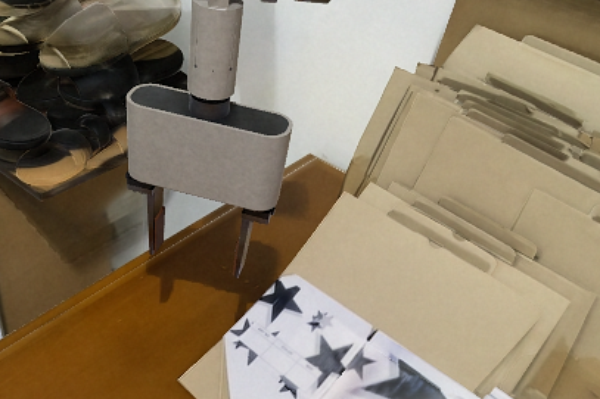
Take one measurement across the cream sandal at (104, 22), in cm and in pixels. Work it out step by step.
Actual size ≈ 9.9 cm
Edges: (93, 3), (123, 55)
Size in the image = √((123 - 93)² + (55 - 3)²) = 60 px
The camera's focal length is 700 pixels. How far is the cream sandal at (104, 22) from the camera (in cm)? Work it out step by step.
Distance from the camera = focal length · actual size / size in the image = 700 · 9.9 / 60 = 115.5 cm
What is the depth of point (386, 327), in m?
0.807
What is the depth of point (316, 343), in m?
0.824
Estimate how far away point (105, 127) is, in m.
1.193
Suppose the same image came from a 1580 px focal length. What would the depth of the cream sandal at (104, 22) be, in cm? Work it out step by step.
Distance from the camera = focal length · actual size / size in the image = 1580 · 9.9 / 60 = 260.7 cm
